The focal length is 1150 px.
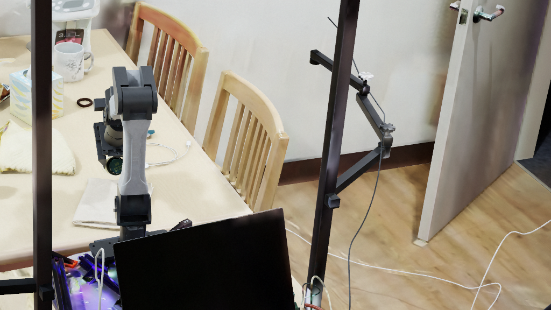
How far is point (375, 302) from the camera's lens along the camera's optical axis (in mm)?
4093

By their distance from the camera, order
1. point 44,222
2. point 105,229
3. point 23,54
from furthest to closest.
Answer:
point 23,54 > point 105,229 > point 44,222

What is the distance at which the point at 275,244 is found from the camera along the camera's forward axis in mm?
2382

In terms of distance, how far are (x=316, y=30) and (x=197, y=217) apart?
161.8 cm

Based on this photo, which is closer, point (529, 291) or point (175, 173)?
point (175, 173)

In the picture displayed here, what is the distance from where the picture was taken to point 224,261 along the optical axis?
2329 mm

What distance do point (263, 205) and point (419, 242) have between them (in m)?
1.283

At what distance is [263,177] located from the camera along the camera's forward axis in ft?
10.919

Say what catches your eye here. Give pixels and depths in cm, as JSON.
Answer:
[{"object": "white cup", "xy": [73, 62], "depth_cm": 362.3}, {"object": "white charger", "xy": [187, 145], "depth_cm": 335.3}, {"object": "door", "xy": [503, 54], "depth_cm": 447.6}, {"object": "wooden chair", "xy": [261, 135], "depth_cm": 343.7}]

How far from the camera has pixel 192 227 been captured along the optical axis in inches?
90.56

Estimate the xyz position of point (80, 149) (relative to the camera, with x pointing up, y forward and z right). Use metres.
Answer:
(0.015, 3.282, -0.555)

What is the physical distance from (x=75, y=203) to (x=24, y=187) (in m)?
0.159

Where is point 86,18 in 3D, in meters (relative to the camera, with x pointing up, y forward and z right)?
(0.439, 3.693, -0.604)

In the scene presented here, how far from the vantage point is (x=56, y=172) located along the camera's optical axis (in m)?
3.143

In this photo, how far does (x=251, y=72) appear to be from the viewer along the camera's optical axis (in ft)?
14.526

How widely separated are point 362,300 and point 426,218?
1.649 feet

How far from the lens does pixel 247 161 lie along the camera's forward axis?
11.572 ft

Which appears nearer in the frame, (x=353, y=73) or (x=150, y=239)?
(x=150, y=239)
